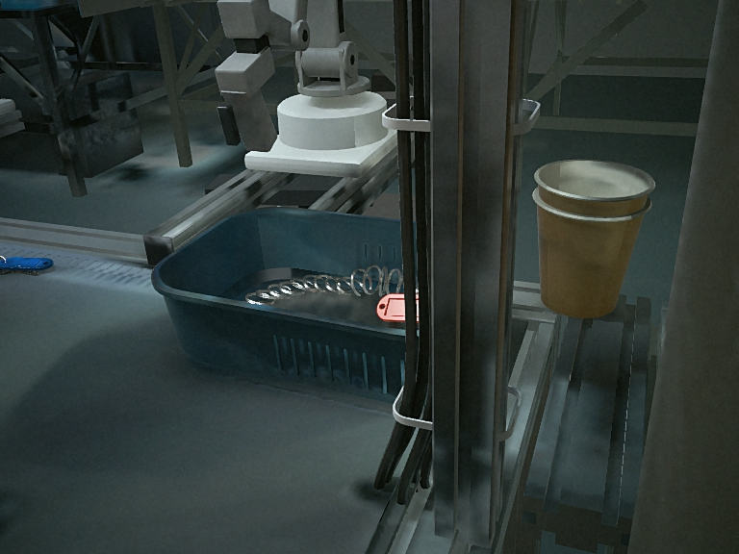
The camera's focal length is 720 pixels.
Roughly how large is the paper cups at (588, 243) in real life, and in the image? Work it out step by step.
Real size ≈ 12.4 cm
Edges: (581, 318), (596, 159)
Apparent size = √((596 - 581)² + (318 - 159)²) = 160 px
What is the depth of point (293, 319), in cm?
44.0
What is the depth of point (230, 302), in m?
0.46
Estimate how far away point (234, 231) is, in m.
0.59
